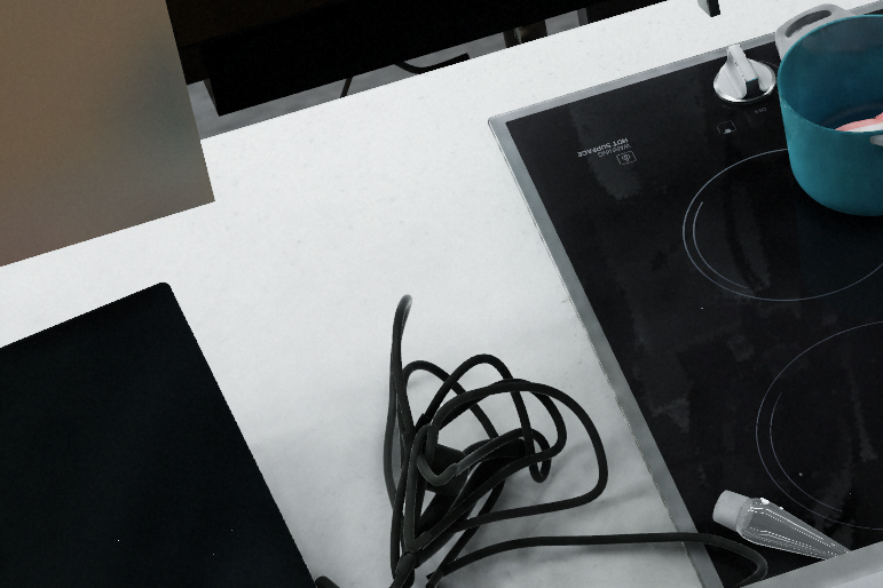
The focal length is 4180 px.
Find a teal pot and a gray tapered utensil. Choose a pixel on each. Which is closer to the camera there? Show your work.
Teal pot: at (854, 61), depth ≈ 268.4 cm
Gray tapered utensil: at (761, 521), depth ≈ 241.7 cm
Comparison: 241.7 < 268.4
Answer: gray tapered utensil
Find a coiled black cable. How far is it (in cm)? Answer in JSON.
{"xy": [431, 469], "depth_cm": 242.9}
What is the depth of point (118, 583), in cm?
240.8
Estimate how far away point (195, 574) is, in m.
2.414
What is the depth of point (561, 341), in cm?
258.8
